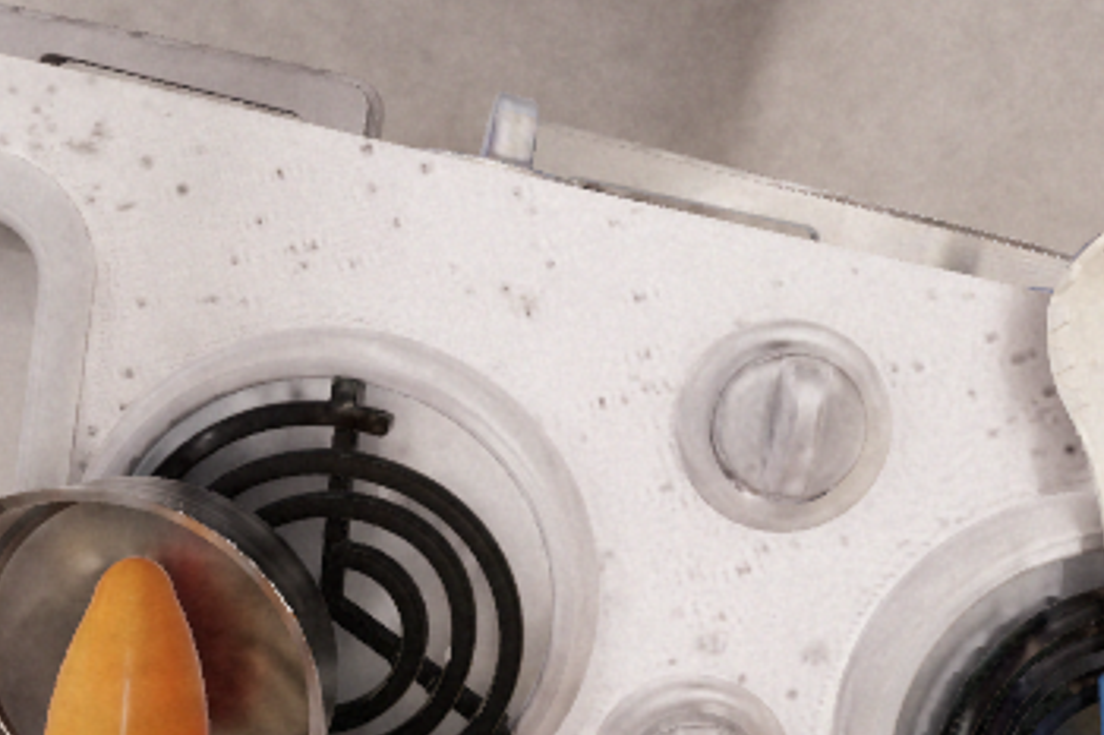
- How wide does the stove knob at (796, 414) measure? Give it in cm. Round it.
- Somewhere near 4 centimeters.
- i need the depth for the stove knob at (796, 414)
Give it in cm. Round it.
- The camera is 21 centimeters from the stove knob at (796, 414).
